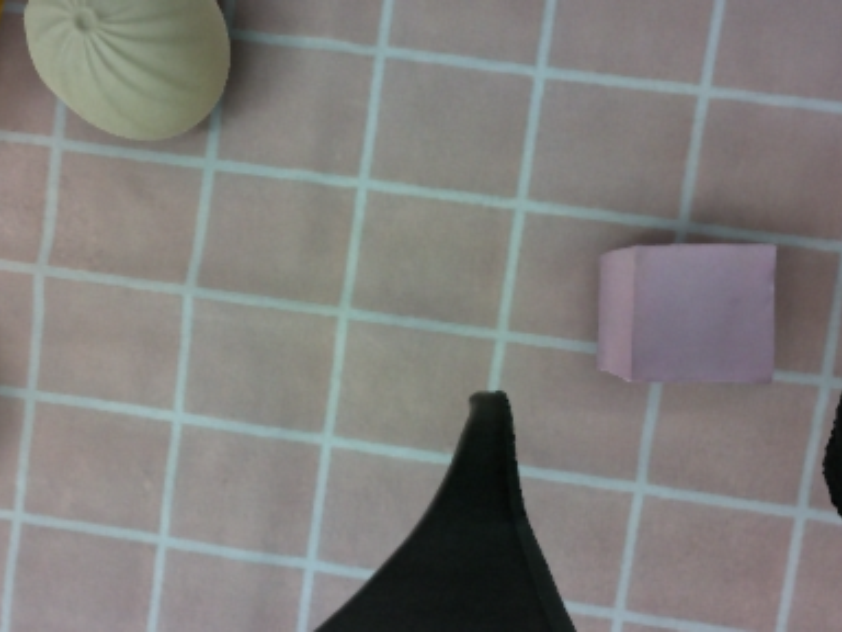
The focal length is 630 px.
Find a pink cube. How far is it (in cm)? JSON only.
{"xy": [722, 334], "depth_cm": 15.1}
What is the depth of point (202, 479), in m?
0.196
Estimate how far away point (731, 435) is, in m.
0.187
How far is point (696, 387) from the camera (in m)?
0.186
